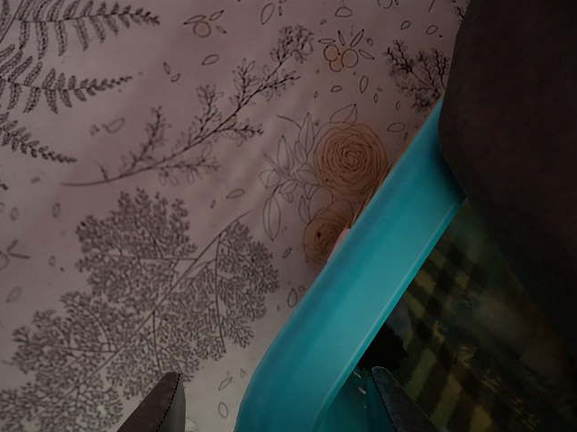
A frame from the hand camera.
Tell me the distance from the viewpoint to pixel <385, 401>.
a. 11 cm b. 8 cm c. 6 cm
b
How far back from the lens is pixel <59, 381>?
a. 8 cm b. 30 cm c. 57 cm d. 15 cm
d
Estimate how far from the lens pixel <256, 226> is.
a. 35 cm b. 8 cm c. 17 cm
c
